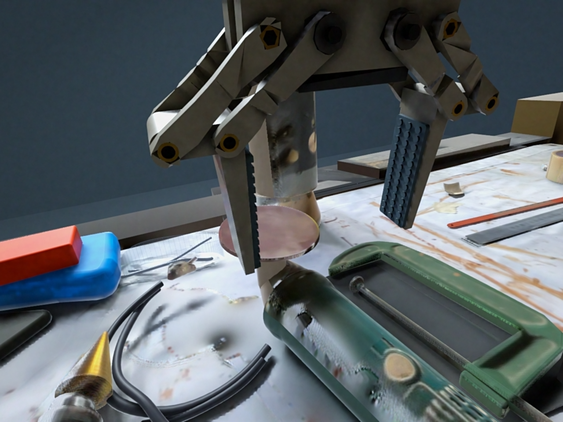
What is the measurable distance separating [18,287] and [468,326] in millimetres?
484

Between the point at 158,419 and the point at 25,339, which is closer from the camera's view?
the point at 158,419

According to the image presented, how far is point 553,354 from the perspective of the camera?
0.806 ft

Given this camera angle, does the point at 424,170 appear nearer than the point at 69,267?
Yes

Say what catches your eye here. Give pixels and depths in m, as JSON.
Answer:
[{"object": "black power cables", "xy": [246, 373], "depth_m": 0.259}, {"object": "blue case", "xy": [82, 278], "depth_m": 0.363}, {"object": "red box", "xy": [37, 254], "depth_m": 0.362}]

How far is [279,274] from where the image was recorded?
292 millimetres

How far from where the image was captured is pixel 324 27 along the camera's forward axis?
89 mm

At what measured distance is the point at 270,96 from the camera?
9.7cm

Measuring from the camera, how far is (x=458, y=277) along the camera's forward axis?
0.342 m

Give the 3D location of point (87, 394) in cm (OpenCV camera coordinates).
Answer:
(-14.3, 13.6, 23.2)

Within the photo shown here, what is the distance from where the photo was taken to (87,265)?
14.97 inches

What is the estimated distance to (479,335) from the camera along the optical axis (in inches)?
11.17

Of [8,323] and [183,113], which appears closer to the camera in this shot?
[183,113]

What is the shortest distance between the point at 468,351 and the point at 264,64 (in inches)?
11.56

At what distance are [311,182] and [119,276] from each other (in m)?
0.290

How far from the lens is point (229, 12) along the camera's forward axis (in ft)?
0.318

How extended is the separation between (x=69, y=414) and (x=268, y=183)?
1.080ft

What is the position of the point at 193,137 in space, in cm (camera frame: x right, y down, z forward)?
(-2.6, -2.2, 9.3)
